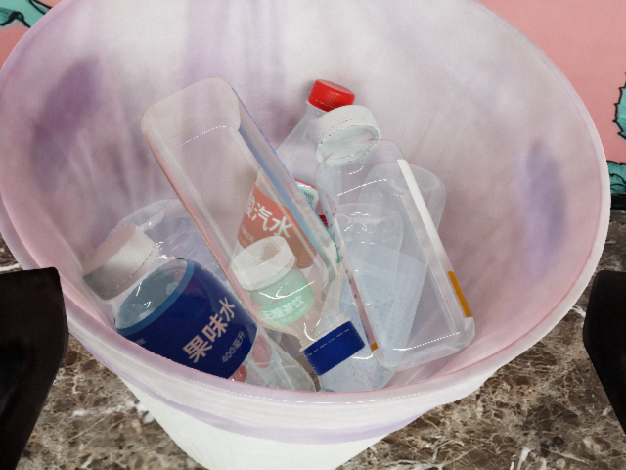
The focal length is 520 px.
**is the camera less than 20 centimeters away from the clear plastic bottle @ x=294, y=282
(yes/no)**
no

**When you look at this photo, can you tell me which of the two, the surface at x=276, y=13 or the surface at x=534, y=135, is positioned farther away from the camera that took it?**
The farther one is the surface at x=276, y=13.

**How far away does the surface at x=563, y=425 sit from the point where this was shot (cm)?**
That's 46.7 centimeters.

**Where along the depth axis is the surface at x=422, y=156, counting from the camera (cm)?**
About 35.7 centimeters from the camera.

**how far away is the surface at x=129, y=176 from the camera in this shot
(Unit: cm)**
Close to 33.0 centimeters.

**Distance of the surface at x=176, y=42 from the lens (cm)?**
30.7 centimeters.

